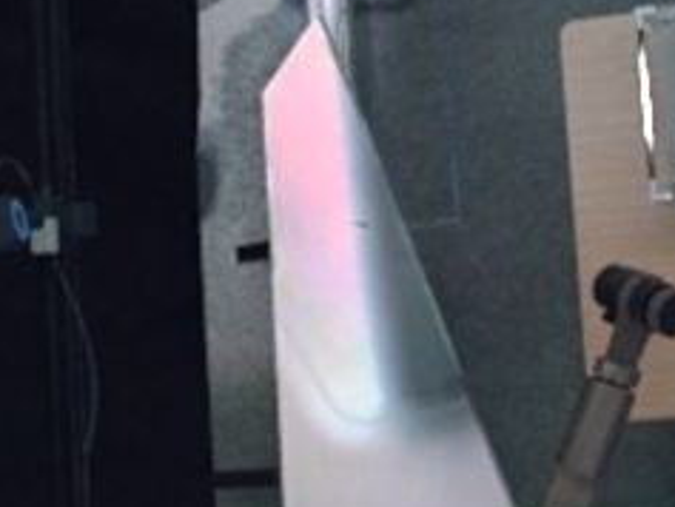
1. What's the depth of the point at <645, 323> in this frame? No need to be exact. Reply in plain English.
By my estimate, the point at <645, 323> is 2.7 m from the camera.
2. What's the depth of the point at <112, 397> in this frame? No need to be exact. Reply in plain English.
The depth of the point at <112, 397> is 3.8 m.
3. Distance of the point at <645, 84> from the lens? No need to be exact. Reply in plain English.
By my estimate, the point at <645, 84> is 3.1 m from the camera.
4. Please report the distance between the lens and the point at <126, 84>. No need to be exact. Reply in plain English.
Looking through the camera, the point at <126, 84> is about 3.9 m away.
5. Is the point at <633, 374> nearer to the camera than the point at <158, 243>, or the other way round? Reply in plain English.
Weighing the point at <158, 243> against the point at <633, 374> for camera distance, the nearer is the point at <633, 374>.
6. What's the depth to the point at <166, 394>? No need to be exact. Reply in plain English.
The point at <166, 394> sits 4.0 m from the camera.
